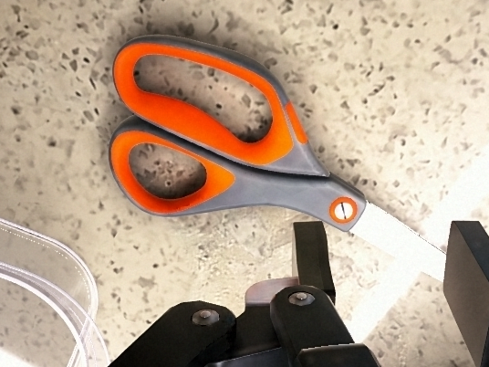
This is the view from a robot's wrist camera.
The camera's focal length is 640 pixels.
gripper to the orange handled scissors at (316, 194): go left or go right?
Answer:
left
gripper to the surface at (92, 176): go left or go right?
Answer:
left
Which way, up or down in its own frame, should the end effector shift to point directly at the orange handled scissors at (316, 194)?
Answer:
down
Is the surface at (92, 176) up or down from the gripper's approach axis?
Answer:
down
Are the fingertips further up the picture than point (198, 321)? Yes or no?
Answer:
yes
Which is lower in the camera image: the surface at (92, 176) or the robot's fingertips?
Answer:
the robot's fingertips
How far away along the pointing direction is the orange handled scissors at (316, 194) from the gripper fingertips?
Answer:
approximately 0.099 meters
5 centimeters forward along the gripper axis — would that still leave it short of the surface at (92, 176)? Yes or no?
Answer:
yes
